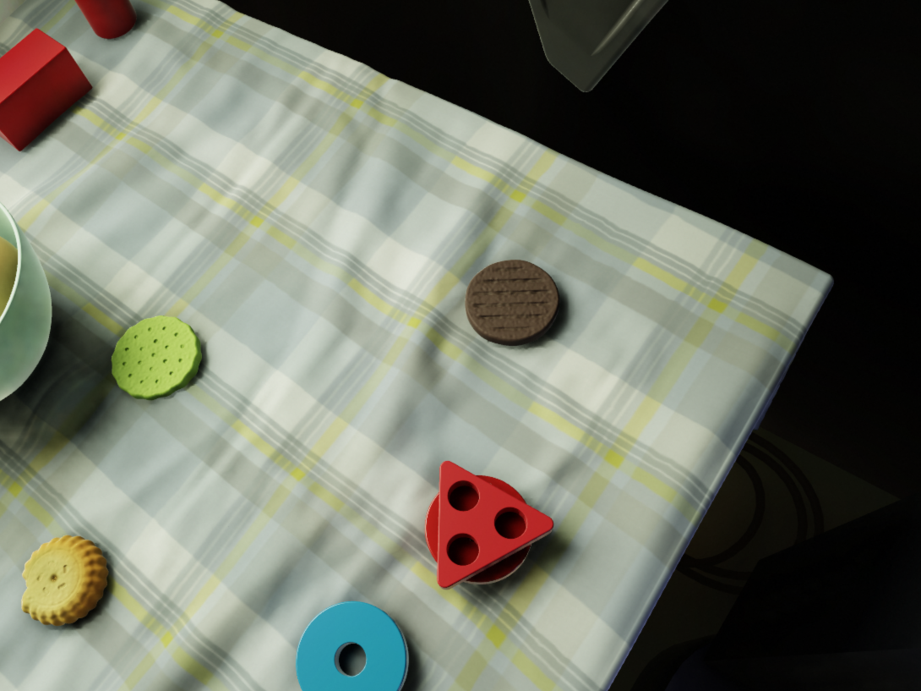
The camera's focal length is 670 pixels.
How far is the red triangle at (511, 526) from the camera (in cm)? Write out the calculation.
Real span ≈ 4.5 cm
Edge pixels: (438, 525), (552, 527)
Span in pixels = sqrt((552 - 438)^2 + (527 - 525)^2) = 114 px
Depth = focal length * real span / span in pixels = 670 * 4.5 / 114 = 26.4 cm
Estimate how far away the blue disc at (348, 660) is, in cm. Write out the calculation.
Real span ≈ 4.6 cm
Edge pixels: (295, 660), (408, 660)
Span in pixels = 408 - 295 = 113 px
Depth = focal length * real span / span in pixels = 670 * 4.6 / 113 = 27.3 cm
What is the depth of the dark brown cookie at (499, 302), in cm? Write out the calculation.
Real span ≈ 4.4 cm
Edge pixels: (464, 302), (559, 302)
Span in pixels = 559 - 464 = 95 px
Depth = focal length * real span / span in pixels = 670 * 4.4 / 95 = 31.0 cm
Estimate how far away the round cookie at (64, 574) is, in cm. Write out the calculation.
Real span ≈ 3.8 cm
Edge pixels: (63, 624), (66, 535)
Span in pixels = sqrt((66 - 63)^2 + (624 - 535)^2) = 89 px
Depth = focal length * real span / span in pixels = 670 * 3.8 / 89 = 28.6 cm
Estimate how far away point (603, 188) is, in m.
0.339
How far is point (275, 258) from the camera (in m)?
0.349
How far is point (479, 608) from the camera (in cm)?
27.6
